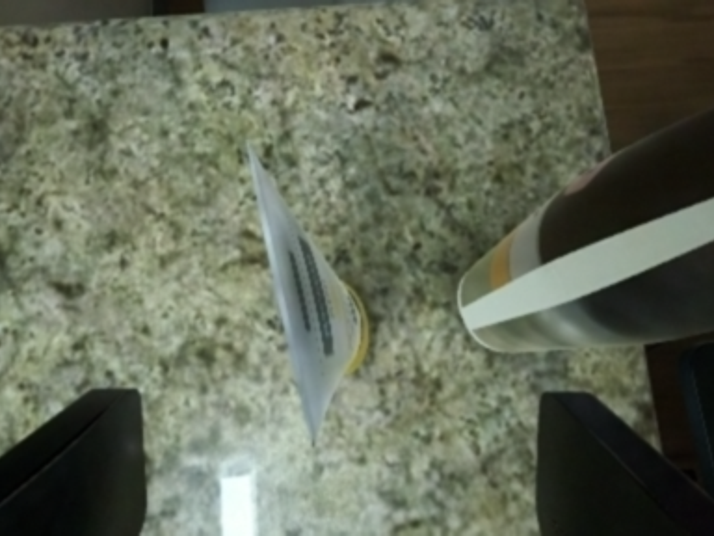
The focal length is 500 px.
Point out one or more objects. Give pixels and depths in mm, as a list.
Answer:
- dark grey container (607, 231): 107 mm
- white container (307, 281): 119 mm

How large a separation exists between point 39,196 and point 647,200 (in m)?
0.283

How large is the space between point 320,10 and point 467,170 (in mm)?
126

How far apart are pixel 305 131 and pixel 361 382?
137 mm

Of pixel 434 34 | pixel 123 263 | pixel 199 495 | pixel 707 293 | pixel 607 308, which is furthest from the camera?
pixel 434 34

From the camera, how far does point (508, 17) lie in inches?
11.17

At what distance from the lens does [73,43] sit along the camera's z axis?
0.925 feet

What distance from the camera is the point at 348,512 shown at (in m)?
0.238

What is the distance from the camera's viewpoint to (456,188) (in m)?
0.266

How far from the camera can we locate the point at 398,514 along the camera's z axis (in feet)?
0.780

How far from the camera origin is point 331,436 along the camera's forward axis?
0.801ft

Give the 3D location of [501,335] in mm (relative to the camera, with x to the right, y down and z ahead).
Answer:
(59, 28, 203)

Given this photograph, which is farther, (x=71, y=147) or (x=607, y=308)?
(x=71, y=147)

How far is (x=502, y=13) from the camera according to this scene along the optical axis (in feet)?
0.932

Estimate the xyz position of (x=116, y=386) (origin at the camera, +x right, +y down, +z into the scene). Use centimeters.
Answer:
(-12.0, 5.9, 24.9)

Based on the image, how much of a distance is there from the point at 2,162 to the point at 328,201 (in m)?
0.178

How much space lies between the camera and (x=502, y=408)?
246 millimetres

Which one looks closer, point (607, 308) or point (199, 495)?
point (607, 308)
